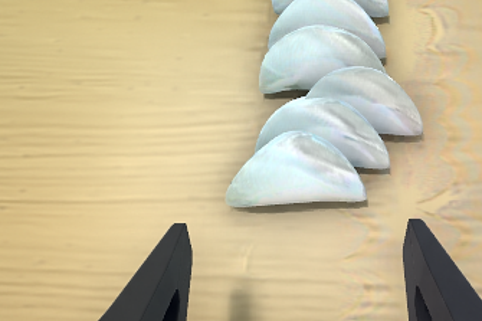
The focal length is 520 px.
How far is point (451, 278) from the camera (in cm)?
10.1
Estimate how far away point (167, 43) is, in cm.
20.2
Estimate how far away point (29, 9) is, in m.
0.211
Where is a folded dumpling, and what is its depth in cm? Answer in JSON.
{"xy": [311, 161], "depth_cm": 16.3}
